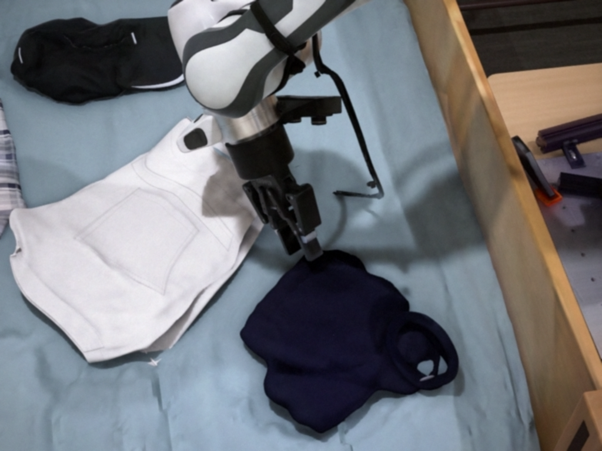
<question>How far is the point at (x=581, y=6) located from the black cap at (x=114, y=56), in meters? Digits only.</question>
<answer>1.75</answer>
<question>Please verify whether the lens is less than 0.66 m from the dark navy garment at (x=327, y=379). True or false?</question>
<answer>false</answer>
<question>Does the black cap at (x=114, y=56) or the point at (x=85, y=318) sit farther from the camera?</question>
<answer>black cap at (x=114, y=56)</answer>
<question>What's the camera depth reading for the point at (x=42, y=316), in meters? Digits only.</question>
<answer>1.40</answer>
